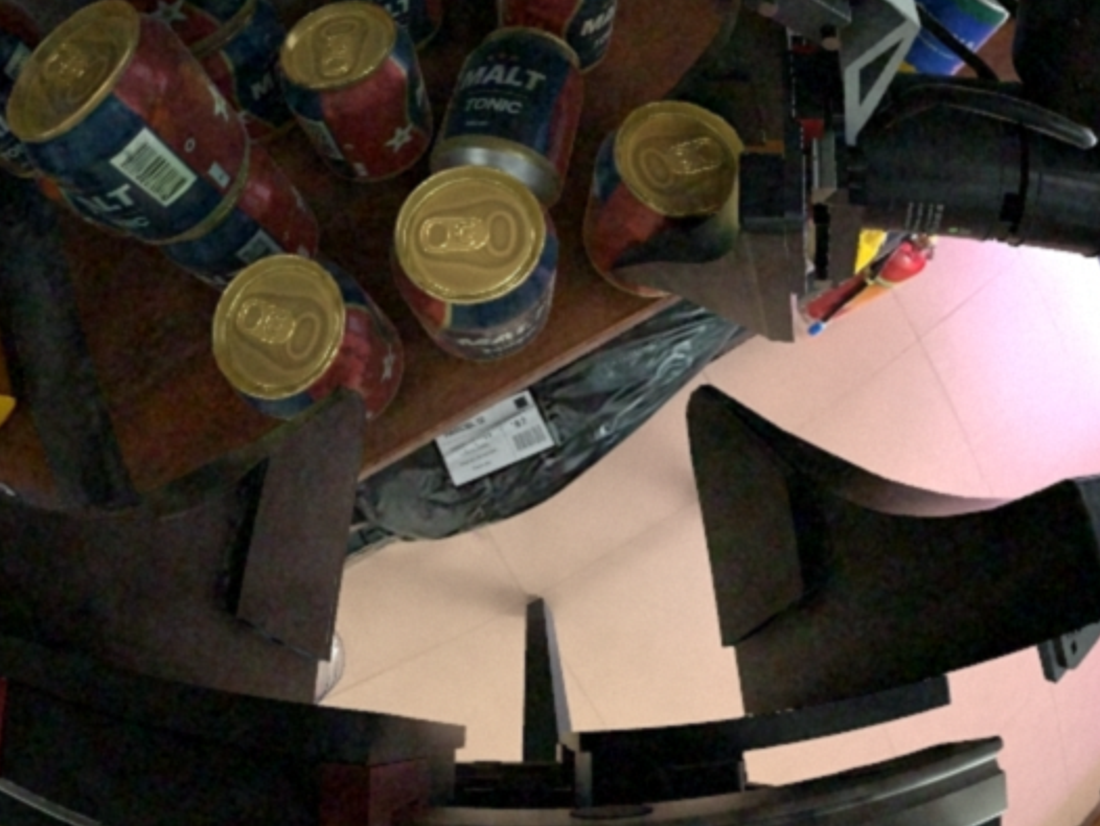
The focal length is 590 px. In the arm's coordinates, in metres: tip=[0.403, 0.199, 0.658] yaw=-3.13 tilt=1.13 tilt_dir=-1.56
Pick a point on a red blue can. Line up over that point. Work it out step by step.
Red blue can: at (101, 76)
Spot straight below the gripper: (526, 456)
Offset right in the image ≈ -0.122 m
Offset up in the image ≈ 0.088 m
Image right, in the arm's axes = (cos(yaw), sin(yaw)) = (cos(-3.13), sin(-3.13)) = (-1.000, -0.012)
Image up, in the arm's axes = (-sin(yaw), cos(yaw)) = (0.012, -1.000)
Move = offset right × image right + offset up × image up = -0.122 × (-1.000, -0.012) + 0.088 × (0.012, -1.000) = (0.123, -0.087) m
Goal = tip + move = (0.403, 0.199) + (0.123, -0.087) = (0.526, 0.112) m
Length of the move = √(0.123² + (-0.087)²) = 0.151 m
Lined up already (within 0.02 m)? 0.151 ≥ 0.02, so no
